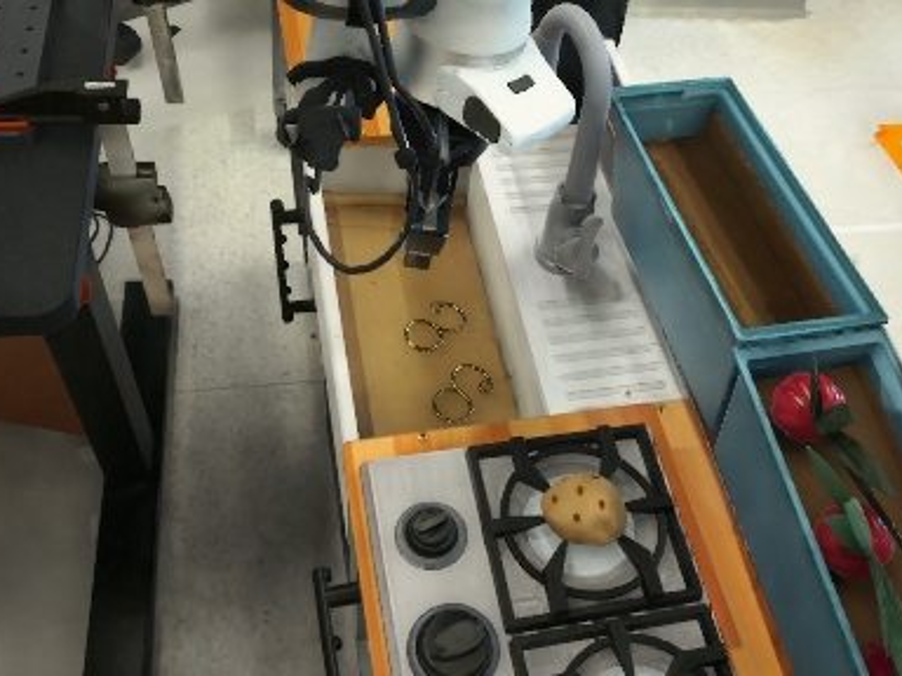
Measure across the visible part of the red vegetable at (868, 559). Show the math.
True span ≈ 3.2 cm
Opposite edges: (841, 577), (892, 544)
Span in the image = sqrt((892 - 841)^2 + (577 - 544)^2) = 61 px
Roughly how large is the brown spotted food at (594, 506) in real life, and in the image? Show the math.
True span ≈ 5.3 cm
Opposite edges: (547, 523), (621, 498)
Span in the image = sqrt((621 - 547)^2 + (523 - 498)^2) = 78 px
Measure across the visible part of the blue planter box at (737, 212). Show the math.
True span ≈ 14.2 cm
Opposite edges: (639, 276), (796, 175)
Span in the image = sqrt((796 - 639)^2 + (276 - 175)^2) = 187 px
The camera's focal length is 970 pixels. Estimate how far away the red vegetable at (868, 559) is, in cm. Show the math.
Depth = focal length * true span / span in the image = 970 * 3.2 / 61 = 50.9 cm
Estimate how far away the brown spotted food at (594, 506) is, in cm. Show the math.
Depth = focal length * true span / span in the image = 970 * 5.3 / 78 = 65.9 cm
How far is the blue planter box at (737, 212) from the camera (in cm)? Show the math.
Depth = focal length * true span / span in the image = 970 * 14.2 / 187 = 73.7 cm
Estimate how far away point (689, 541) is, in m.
0.70
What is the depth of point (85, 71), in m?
0.71
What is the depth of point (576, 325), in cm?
81.6
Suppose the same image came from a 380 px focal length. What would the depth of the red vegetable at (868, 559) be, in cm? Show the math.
Depth = focal length * true span / span in the image = 380 * 3.2 / 61 = 19.9 cm
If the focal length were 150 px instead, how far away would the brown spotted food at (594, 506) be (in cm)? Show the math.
Depth = focal length * true span / span in the image = 150 * 5.3 / 78 = 10.2 cm
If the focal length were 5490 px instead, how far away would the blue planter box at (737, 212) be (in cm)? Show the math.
Depth = focal length * true span / span in the image = 5490 * 14.2 / 187 = 416.9 cm
